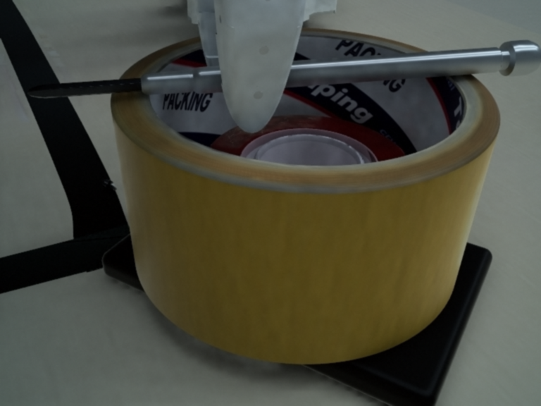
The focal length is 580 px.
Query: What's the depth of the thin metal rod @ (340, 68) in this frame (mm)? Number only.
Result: 136
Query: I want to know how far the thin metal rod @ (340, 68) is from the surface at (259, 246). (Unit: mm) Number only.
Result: 50
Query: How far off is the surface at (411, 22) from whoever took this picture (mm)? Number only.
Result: 371
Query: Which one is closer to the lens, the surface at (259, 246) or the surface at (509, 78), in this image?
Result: surface at (259, 246)
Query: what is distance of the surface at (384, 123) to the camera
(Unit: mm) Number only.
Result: 175
